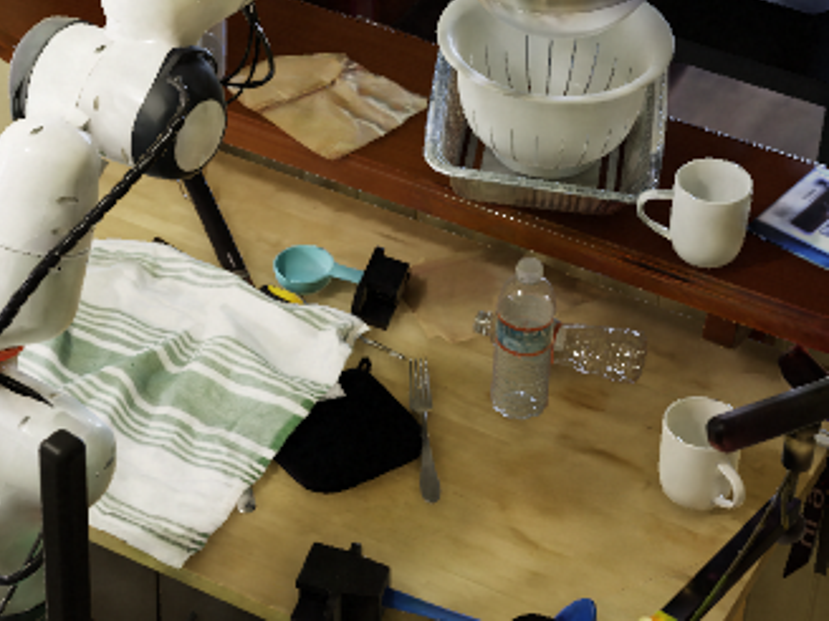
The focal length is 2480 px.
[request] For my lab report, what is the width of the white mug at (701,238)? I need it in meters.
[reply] 0.11 m
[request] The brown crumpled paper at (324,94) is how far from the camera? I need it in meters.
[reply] 2.99 m
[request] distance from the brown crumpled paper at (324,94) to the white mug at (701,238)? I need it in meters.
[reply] 0.53 m
